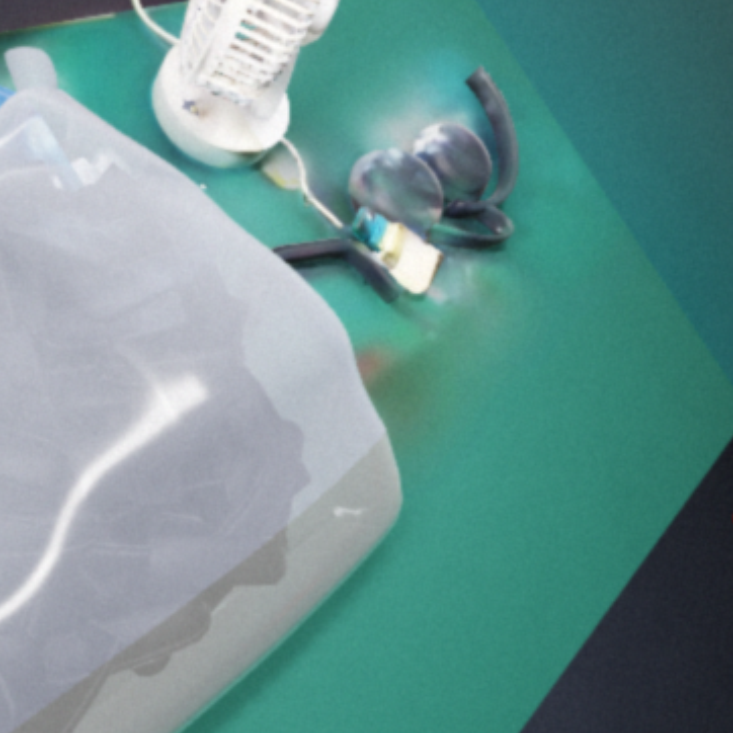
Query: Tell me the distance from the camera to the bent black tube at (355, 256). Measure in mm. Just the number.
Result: 565
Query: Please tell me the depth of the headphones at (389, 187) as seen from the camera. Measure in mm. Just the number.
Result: 592
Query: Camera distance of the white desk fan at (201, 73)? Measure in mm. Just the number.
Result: 406
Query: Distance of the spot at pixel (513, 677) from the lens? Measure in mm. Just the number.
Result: 545
